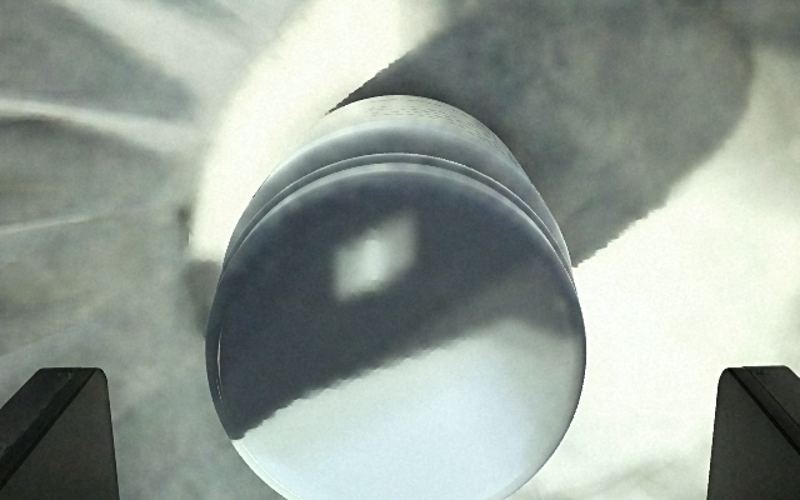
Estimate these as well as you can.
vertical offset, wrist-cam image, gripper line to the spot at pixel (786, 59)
1.6 inches up.

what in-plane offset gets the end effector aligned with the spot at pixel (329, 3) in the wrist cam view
0.5 inches to the left, then 1.9 inches up.

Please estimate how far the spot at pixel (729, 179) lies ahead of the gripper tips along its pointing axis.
Around 2.4 inches.

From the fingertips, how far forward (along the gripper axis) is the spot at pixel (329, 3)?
Around 2.4 inches.

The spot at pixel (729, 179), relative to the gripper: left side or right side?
Right.

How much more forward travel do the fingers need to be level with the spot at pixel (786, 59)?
Around 2.0 inches.

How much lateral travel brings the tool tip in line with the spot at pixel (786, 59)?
2.4 inches to the right.

